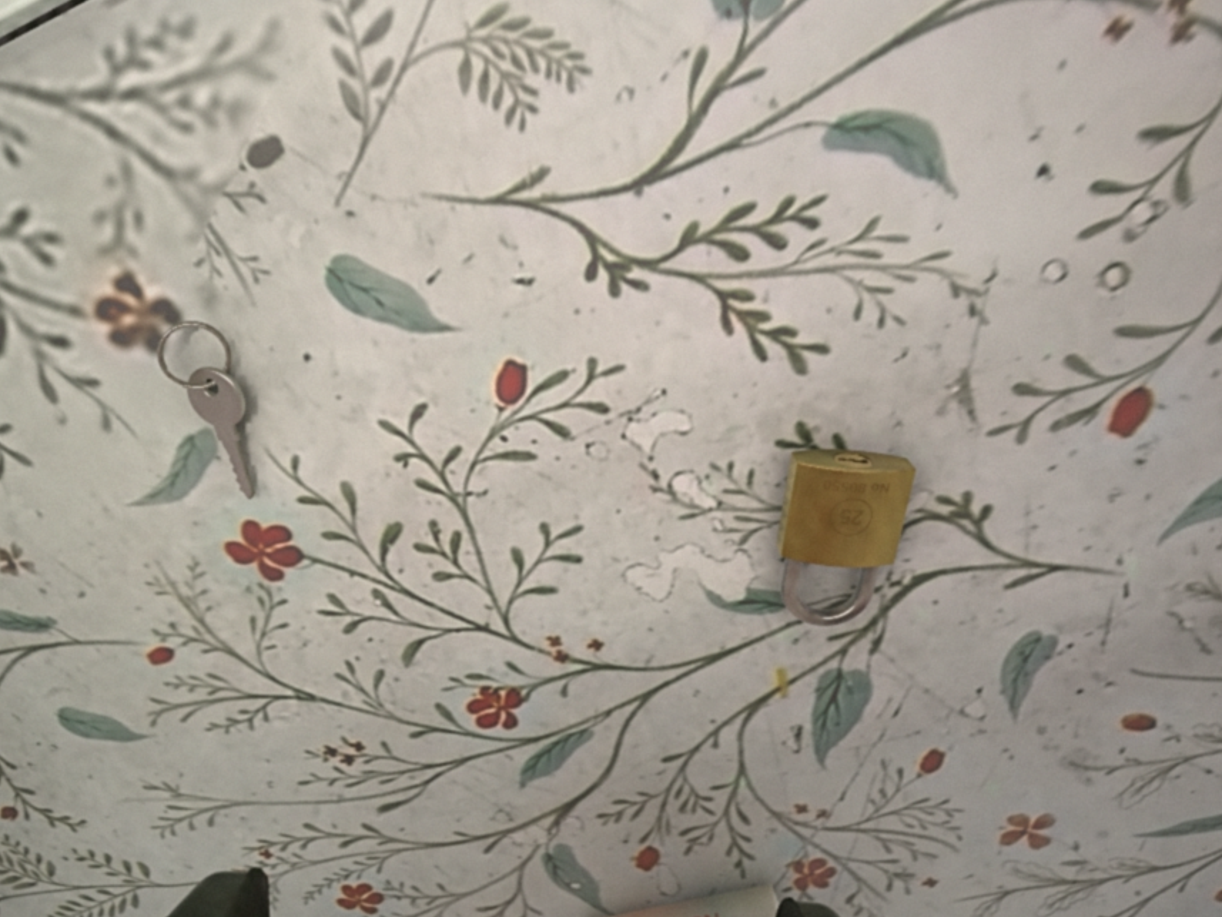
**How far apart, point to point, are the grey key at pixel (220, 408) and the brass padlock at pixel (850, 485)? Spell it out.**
Six inches.

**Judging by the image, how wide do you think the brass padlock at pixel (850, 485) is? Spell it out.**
One inch.

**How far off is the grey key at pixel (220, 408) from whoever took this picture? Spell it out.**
Seven inches.

